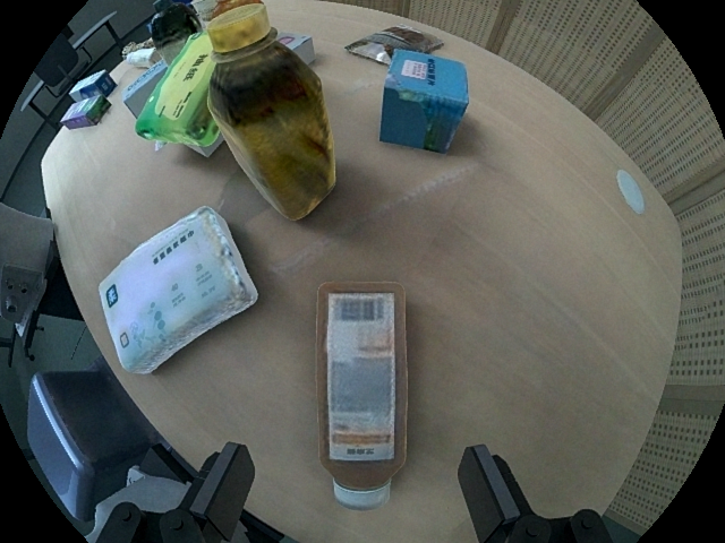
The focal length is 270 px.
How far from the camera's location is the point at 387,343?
0.158m

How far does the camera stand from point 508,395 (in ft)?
0.627

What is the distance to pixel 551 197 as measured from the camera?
0.238 metres

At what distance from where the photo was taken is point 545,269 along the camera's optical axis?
0.218 meters

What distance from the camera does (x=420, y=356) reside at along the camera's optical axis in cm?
20.0

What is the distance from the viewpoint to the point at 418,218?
22.8cm

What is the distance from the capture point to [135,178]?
24.4 centimetres

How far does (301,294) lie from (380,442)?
12.8 cm

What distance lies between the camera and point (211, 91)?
10.2 cm

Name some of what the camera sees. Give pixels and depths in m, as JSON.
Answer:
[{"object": "brown bottle", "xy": [363, 391], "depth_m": 0.151}, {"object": "pale blue disc", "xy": [629, 184], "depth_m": 0.250}, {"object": "flat foil packet", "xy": [385, 43], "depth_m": 0.274}, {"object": "light blue box", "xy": [420, 95], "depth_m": 0.180}]

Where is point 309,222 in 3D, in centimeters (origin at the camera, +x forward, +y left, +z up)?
(22.6, 4.6, 4.3)

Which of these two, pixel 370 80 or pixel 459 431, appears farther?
pixel 370 80

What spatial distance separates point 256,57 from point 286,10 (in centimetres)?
53.0

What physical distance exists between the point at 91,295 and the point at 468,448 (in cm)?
40.1

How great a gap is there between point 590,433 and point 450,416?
0.189m

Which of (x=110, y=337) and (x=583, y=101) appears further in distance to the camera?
(x=583, y=101)

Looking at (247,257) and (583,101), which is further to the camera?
(583,101)

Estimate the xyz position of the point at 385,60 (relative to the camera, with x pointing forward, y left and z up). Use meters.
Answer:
(0.276, -0.031, 0.283)
